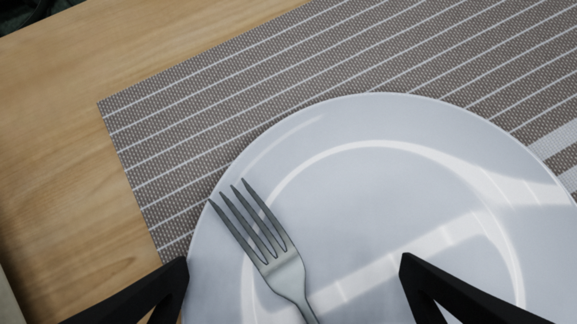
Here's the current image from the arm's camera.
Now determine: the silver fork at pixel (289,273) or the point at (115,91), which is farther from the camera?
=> The more distant is the point at (115,91).
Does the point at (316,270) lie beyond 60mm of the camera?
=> Yes.
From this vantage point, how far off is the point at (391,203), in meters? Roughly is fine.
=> Roughly 0.13m from the viewpoint.
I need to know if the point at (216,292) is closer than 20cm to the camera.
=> Yes.
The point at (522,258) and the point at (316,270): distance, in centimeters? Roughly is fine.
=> Somewhere around 11cm.
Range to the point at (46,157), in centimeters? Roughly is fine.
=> It's roughly 14cm from the lens.
